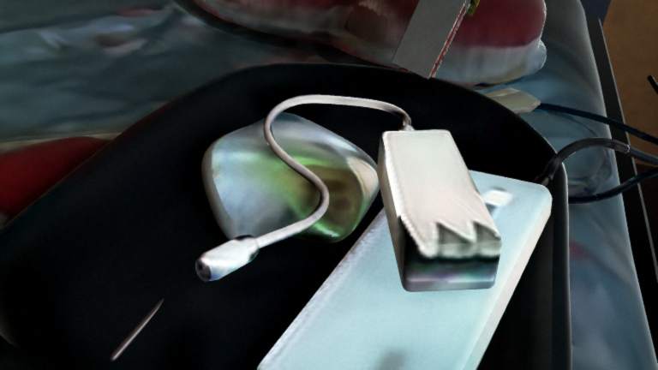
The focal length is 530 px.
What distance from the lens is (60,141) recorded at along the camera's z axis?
308 millimetres

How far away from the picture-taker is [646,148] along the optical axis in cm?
108.1

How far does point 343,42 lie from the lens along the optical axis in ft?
1.520

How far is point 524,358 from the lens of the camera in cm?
19.4

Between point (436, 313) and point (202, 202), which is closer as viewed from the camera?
point (436, 313)

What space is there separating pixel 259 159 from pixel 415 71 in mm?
112

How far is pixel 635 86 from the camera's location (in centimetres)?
102.7

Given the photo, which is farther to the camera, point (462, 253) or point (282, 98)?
point (282, 98)

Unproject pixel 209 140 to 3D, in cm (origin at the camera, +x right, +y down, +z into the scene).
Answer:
(-6.4, -2.4, 28.2)

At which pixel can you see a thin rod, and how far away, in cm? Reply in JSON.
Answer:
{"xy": [117, 350], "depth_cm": 18.3}

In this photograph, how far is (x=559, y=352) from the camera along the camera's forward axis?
0.167m

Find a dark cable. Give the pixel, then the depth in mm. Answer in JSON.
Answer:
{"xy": [551, 172], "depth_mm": 239}

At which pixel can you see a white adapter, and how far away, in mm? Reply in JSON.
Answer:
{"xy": [420, 172], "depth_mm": 200}

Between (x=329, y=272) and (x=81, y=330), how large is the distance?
0.096 m

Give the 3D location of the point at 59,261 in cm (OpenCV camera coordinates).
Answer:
(-10.3, 2.9, 20.0)

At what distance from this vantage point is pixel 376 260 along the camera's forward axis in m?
0.201

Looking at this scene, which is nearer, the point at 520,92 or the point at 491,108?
the point at 491,108

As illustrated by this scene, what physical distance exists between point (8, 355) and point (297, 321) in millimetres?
87

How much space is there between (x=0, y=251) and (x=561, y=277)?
198 millimetres

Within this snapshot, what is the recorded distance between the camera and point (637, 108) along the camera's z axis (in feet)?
3.436
